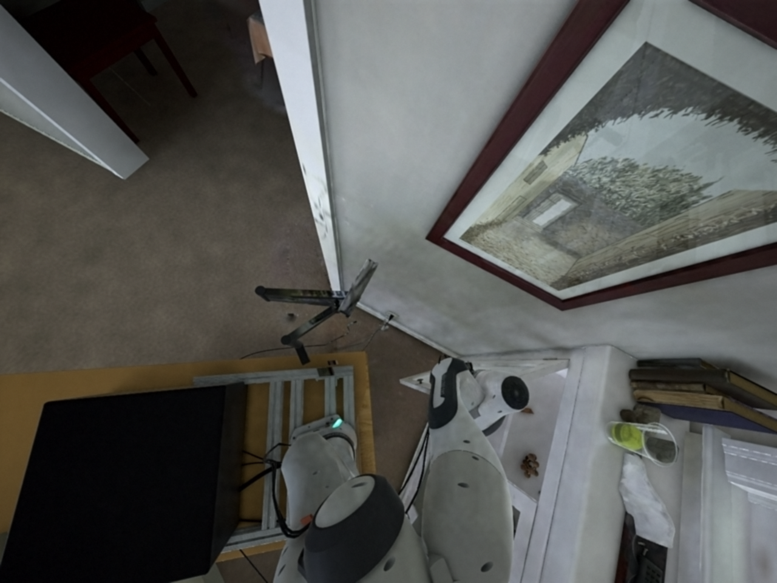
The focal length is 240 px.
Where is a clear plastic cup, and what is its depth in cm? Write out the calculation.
Location: (661, 453)
Edges: (635, 453), (650, 422)
Size in pixels = √((650 - 635)² + (453 - 422)²) = 34 px
Real size ≈ 9.0 cm
Distance from the camera = focal length × real size / size in pixels = 240 × 9.0 / 34 = 63.5 cm
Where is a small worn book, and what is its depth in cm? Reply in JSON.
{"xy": [658, 386], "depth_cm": 67.7}
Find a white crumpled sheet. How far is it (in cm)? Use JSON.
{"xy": [658, 517], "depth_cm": 60.0}
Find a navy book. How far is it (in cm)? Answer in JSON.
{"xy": [677, 404], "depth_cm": 63.7}
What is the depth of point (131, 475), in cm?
60.5
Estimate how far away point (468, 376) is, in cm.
56.3
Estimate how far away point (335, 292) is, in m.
0.737
